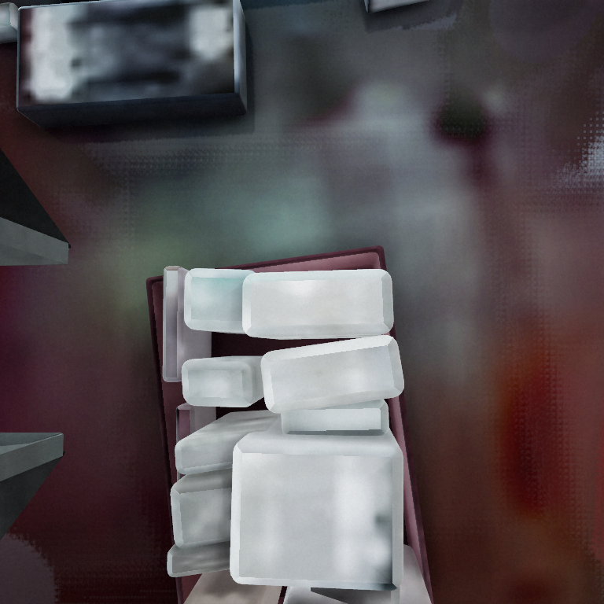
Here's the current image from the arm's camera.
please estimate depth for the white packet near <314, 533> 0.160 m or so.
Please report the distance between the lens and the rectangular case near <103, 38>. 0.247 m from the camera.
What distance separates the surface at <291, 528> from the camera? The depth is 0.161 m.
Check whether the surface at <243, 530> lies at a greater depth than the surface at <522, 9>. no
